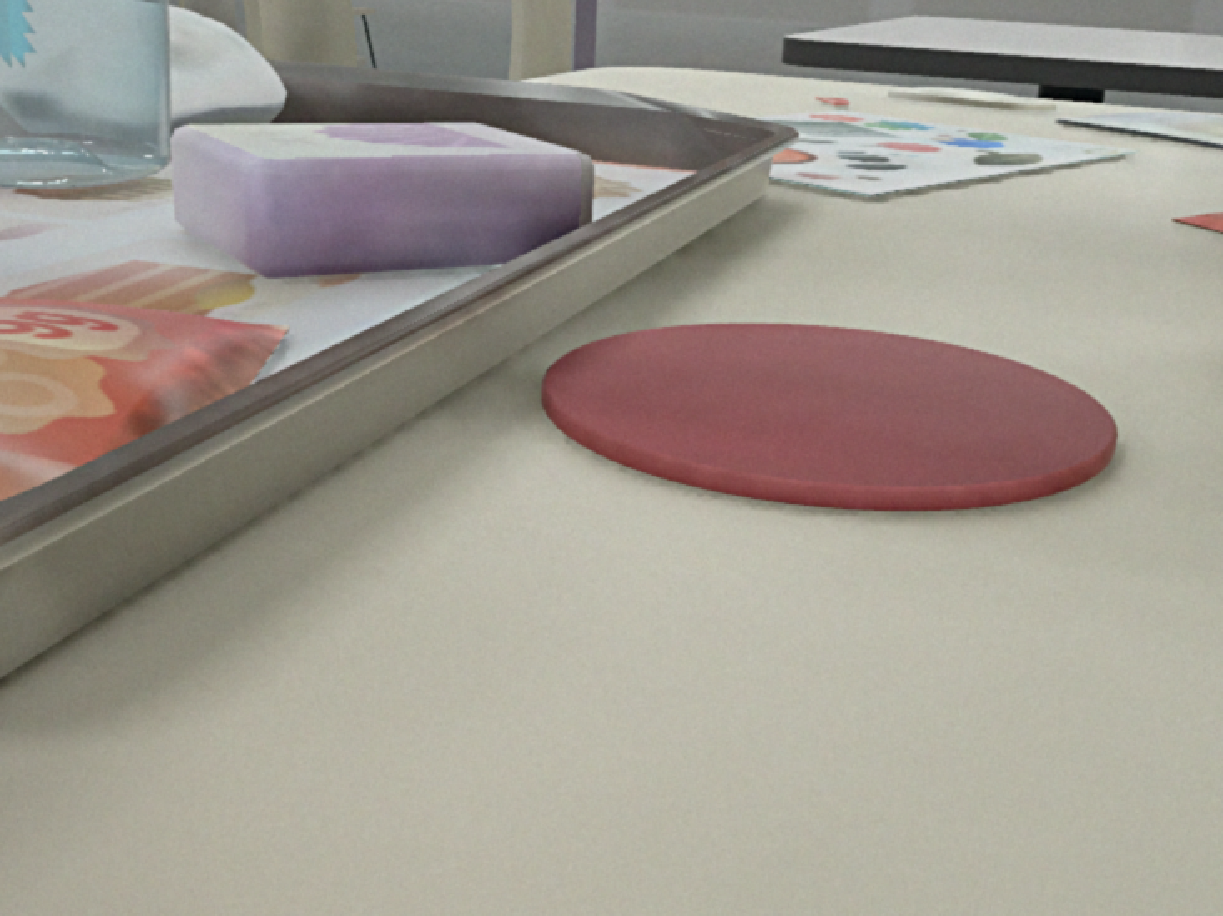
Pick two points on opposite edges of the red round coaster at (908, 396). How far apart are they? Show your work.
Real span ≈ 8.7 cm
Edge pixels: (540, 390), (1115, 443)
Span in pixels = √((1115 − 540)² + (443 − 390)²) = 577 px
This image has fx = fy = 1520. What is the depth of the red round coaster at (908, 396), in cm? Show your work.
Depth = focal length × real span / span in pixels = 1520 × 8.7 / 577 = 22.9 cm
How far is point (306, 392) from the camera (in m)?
0.173
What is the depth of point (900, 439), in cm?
22.0
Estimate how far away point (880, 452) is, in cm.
21.3
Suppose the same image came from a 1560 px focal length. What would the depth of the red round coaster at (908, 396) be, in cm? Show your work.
Depth = focal length × real span / span in pixels = 1560 × 8.7 / 577 = 23.5 cm
